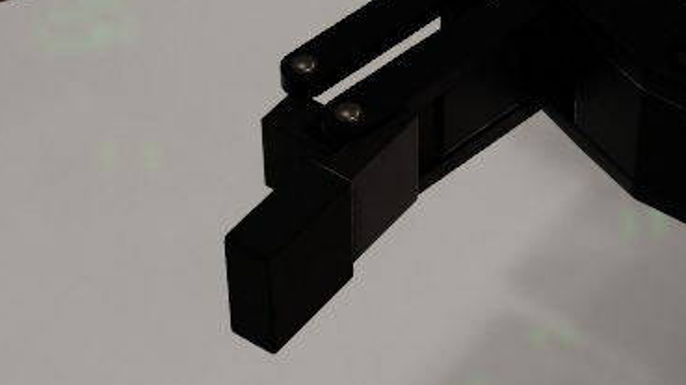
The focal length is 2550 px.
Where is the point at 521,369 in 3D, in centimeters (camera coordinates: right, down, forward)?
(3.9, 3.8, 55.4)

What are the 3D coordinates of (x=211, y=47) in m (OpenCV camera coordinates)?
(-0.032, -0.036, 0.629)

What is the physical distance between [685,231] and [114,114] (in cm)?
13.8

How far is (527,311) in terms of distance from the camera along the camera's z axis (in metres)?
0.566

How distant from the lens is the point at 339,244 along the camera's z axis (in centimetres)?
31.3

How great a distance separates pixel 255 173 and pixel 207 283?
0.121 feet

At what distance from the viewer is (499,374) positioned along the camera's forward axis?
552 mm

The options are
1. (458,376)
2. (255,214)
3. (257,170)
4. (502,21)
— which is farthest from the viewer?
(257,170)

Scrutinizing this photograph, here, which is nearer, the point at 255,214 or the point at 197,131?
the point at 255,214

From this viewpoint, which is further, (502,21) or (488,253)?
(488,253)

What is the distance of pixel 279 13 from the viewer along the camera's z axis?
2.093ft

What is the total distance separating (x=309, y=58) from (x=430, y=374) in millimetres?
238

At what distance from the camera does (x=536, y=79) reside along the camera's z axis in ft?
1.107

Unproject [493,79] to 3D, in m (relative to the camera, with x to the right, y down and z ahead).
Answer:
(0.019, -0.015, 0.330)

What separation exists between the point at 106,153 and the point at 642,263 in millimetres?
128

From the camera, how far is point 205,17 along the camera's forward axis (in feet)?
2.088

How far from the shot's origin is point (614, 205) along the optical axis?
0.591 meters

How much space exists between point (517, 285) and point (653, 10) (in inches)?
9.90

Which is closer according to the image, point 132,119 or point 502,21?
point 502,21

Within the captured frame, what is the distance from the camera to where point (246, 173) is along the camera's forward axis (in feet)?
1.957

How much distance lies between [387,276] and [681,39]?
25.8 centimetres

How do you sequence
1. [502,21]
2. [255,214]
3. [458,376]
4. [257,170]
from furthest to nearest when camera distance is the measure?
1. [257,170]
2. [458,376]
3. [502,21]
4. [255,214]

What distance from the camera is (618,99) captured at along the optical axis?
0.326m
